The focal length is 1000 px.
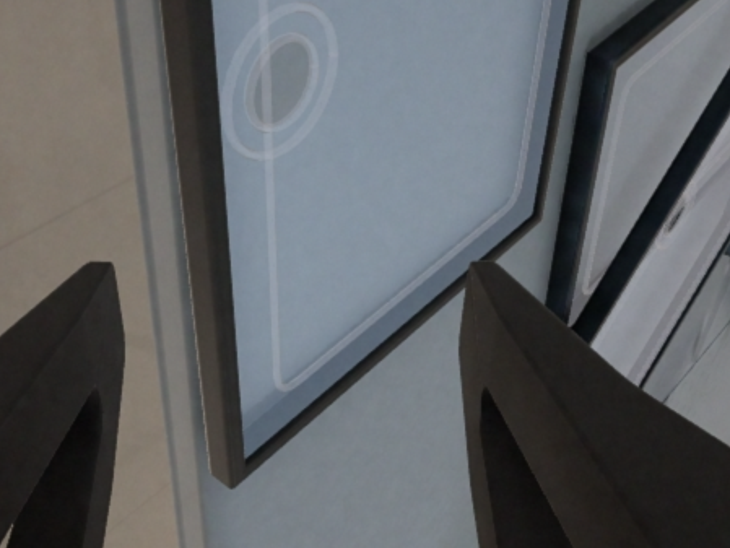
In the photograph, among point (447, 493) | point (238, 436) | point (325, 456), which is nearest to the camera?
point (238, 436)

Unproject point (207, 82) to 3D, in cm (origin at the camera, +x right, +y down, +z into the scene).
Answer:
(-2.9, -3.5, 18.1)

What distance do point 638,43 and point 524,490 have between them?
0.272 meters

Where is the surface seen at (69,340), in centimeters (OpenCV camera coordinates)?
(-2.7, 0.6, 9.1)

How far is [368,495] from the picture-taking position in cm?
36.1

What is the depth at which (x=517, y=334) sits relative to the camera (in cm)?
9.3

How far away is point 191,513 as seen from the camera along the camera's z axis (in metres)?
0.312

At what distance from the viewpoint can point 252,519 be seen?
0.298 meters

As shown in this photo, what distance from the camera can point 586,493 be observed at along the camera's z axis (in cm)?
7.4

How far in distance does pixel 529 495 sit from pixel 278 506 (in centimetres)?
21.3

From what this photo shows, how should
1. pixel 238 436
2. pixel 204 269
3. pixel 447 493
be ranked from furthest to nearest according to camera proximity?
pixel 447 493, pixel 238 436, pixel 204 269

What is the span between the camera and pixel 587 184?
36.9 cm

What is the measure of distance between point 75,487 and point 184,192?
10.7cm

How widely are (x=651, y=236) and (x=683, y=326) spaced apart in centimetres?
25.4

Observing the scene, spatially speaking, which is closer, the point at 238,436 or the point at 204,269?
the point at 204,269

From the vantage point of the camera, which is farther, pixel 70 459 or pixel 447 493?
pixel 447 493

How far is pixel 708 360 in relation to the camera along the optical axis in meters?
0.788

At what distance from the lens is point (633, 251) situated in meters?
0.428

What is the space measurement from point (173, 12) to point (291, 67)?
0.046 meters

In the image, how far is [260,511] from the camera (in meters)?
0.300

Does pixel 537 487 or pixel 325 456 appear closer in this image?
pixel 537 487

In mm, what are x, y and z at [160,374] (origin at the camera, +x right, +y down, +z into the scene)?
(-61, 30, 297)

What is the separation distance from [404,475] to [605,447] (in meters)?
0.315
